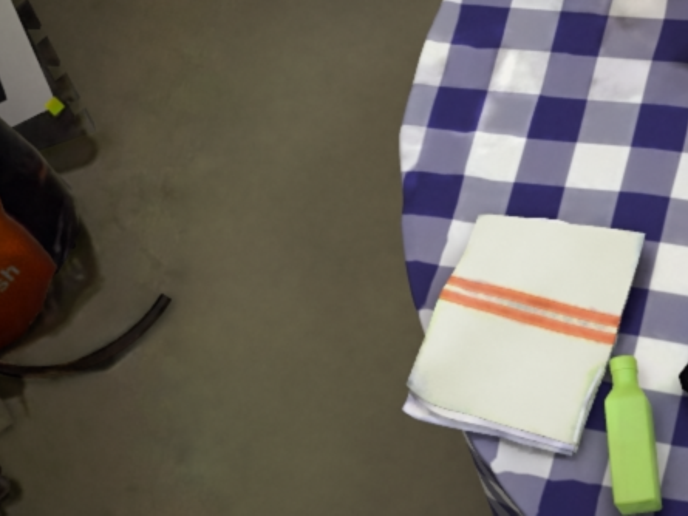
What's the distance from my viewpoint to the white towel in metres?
1.5

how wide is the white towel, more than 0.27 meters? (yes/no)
no

